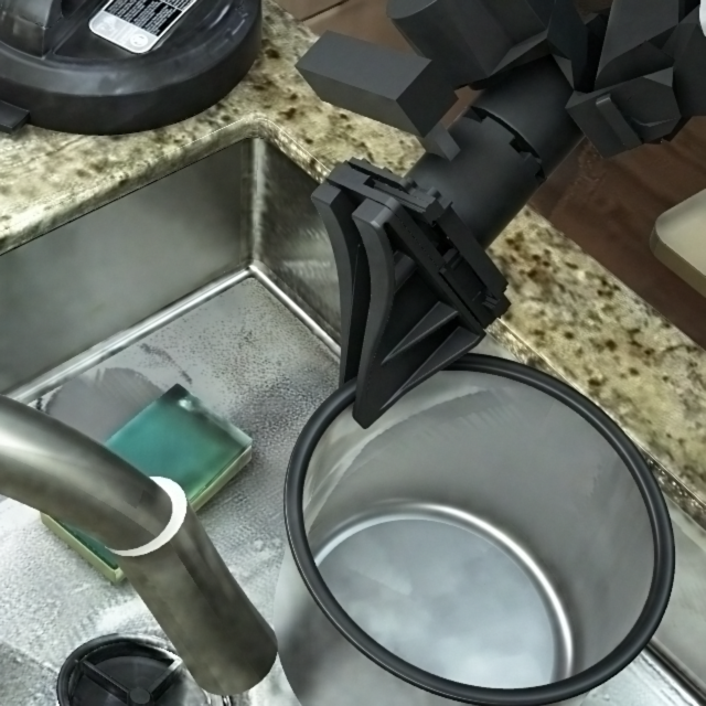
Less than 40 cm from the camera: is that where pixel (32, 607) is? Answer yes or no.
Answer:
No.
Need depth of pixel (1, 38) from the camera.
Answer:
87.2 cm.
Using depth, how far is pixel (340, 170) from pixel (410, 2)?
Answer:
8.9 cm.
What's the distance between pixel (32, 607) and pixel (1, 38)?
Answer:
37.1 cm.
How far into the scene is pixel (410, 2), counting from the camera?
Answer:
64.2 cm.
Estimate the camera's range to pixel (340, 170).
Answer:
66.8 cm.
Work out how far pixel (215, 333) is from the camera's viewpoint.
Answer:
98.6 cm.
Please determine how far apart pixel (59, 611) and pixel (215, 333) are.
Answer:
24.6 cm.
